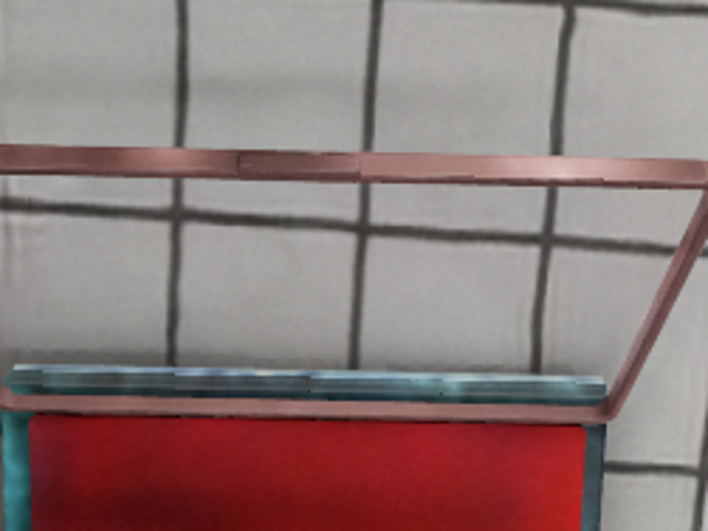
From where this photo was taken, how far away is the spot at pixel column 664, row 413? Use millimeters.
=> The camera is 257 mm from the spot at pixel column 664, row 413.
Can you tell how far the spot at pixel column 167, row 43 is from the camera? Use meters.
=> Its depth is about 0.244 m.
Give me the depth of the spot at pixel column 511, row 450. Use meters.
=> 0.248 m, roughly.
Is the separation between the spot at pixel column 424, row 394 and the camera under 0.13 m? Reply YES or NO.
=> NO
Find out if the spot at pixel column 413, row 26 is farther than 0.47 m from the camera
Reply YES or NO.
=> NO
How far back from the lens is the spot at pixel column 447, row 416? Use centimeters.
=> Maybe 24.3 cm.
